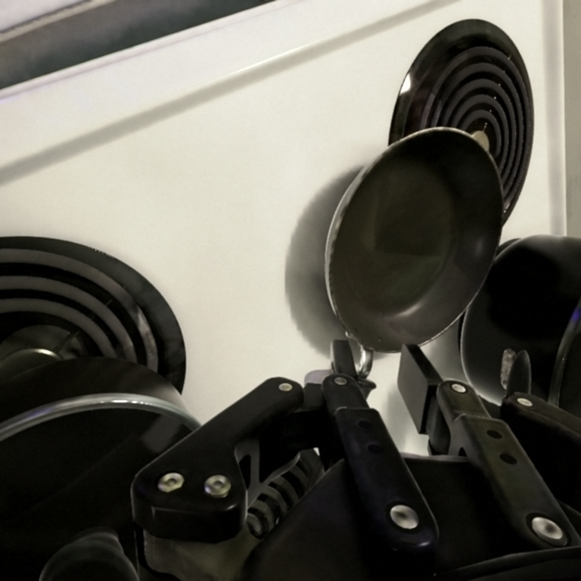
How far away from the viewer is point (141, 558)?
0.081m

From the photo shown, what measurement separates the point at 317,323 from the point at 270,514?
189mm

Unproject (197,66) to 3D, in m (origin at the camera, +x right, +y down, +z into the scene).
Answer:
(-0.059, -0.142, 0.235)

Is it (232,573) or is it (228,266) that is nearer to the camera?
(232,573)

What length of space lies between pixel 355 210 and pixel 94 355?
0.800 ft

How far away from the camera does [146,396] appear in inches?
7.60

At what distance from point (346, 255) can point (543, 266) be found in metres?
0.216

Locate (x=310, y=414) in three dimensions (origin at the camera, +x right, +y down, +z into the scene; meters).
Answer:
(0.006, 0.039, 0.116)

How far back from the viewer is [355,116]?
0.310m

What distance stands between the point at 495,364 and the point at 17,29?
1.623ft

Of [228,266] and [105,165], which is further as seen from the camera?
[228,266]

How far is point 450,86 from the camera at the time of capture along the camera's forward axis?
340 mm

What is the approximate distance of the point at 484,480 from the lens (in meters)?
0.081

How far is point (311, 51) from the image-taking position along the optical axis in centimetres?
26.9

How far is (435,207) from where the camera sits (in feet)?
1.189

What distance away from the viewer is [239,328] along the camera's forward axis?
30.2cm

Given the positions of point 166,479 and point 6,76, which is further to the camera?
point 6,76
